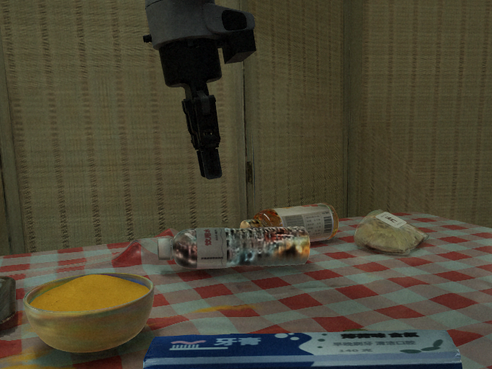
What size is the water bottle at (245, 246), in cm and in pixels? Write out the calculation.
Actual size ≈ 19.3 cm
Opposite edges: (170, 249), (309, 244)
Size in pixels = sqrt((309 - 170)^2 + (249 - 244)^2) = 139 px
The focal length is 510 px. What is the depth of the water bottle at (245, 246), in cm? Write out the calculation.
Depth = focal length * actual size / size in pixels = 510 * 19.3 / 139 = 70.8 cm
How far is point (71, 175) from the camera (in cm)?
98.9
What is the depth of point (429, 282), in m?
0.656
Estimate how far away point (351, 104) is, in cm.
139.0
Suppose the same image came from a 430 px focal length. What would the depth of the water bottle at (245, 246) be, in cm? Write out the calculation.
Depth = focal length * actual size / size in pixels = 430 * 19.3 / 139 = 59.7 cm
